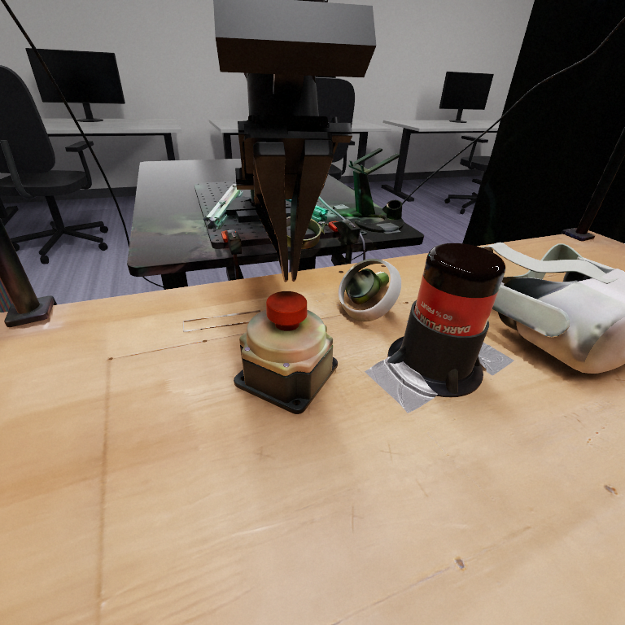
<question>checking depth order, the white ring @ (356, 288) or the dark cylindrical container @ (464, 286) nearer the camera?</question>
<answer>the dark cylindrical container</answer>
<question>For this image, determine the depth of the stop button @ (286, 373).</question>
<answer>0.332 meters</answer>
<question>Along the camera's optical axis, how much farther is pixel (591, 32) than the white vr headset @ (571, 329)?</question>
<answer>0.396 meters</answer>
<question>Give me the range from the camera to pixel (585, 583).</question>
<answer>0.241 meters</answer>
